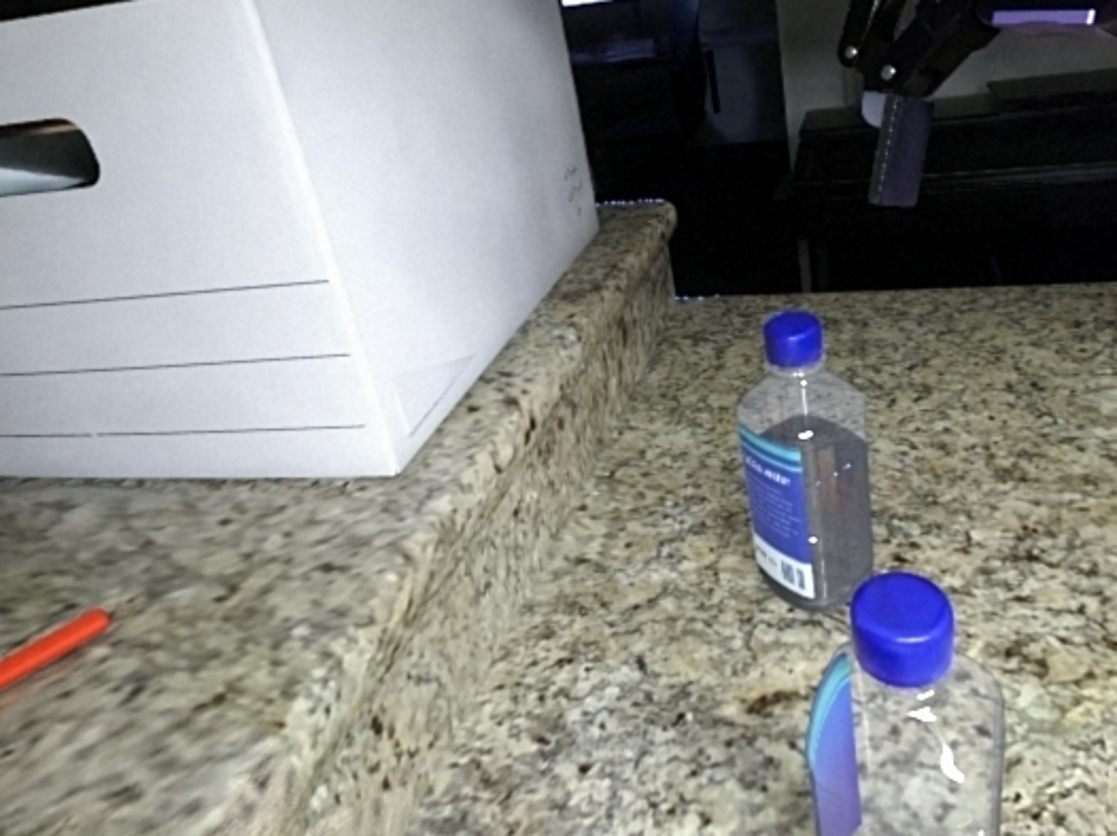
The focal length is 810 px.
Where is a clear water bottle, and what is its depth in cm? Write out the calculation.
Location: (929, 779)
Edge pixels: (815, 826), (999, 834)
Span in pixels = sqrt((999 - 815)^2 + (834 - 826)^2) = 184 px
True span: about 5.8 cm
Depth = focal length * true span / span in pixels = 810 * 5.8 / 184 = 25.5 cm
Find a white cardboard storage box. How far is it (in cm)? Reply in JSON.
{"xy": [436, 206], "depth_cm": 49.6}
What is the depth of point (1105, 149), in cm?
146.8
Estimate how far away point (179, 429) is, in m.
0.469
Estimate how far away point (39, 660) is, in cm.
35.7
